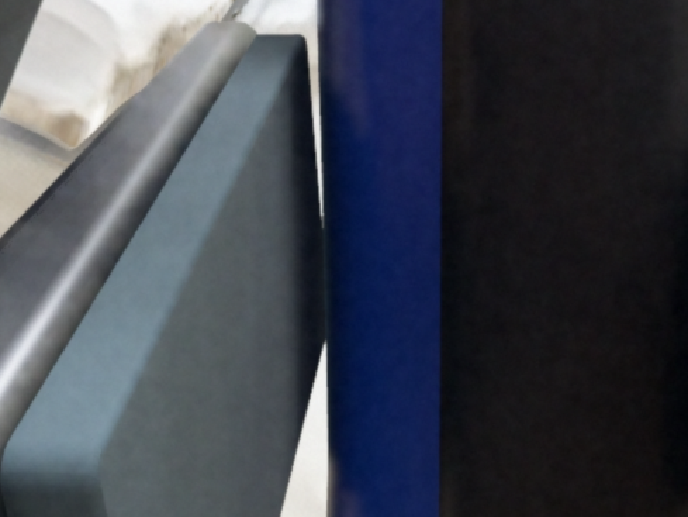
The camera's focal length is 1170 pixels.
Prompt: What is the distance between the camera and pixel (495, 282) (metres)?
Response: roughly 0.063 metres

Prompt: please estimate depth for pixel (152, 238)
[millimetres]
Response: roughly 50 millimetres

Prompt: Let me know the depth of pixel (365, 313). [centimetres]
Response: roughly 6.5 centimetres

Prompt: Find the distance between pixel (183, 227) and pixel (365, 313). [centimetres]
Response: roughly 1.7 centimetres

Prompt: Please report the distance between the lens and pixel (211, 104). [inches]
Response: roughly 2.5 inches

